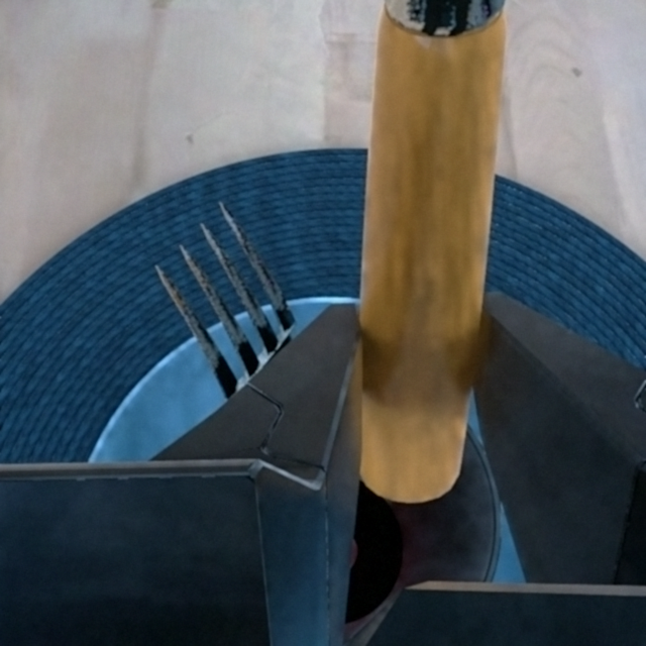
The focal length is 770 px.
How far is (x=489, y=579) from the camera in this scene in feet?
0.586

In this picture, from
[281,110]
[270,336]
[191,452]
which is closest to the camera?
[191,452]

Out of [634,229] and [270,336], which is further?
[634,229]

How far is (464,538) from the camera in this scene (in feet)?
0.686

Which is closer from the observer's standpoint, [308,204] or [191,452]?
[191,452]

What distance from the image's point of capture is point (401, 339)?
0.094 m

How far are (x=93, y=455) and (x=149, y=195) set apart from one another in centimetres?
15.2

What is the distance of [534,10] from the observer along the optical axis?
41.3 cm

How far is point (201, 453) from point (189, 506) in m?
0.026

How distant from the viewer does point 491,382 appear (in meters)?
0.097

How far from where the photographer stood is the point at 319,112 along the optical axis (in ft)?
1.271

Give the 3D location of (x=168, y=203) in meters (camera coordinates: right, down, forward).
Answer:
(-0.073, -0.057, 0.364)

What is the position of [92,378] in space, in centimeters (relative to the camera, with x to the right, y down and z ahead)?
(-10.0, 2.4, 33.3)

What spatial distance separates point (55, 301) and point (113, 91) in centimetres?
11.8

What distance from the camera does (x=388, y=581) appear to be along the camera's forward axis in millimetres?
296

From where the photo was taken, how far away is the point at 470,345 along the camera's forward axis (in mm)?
98

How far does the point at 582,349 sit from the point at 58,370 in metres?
0.288
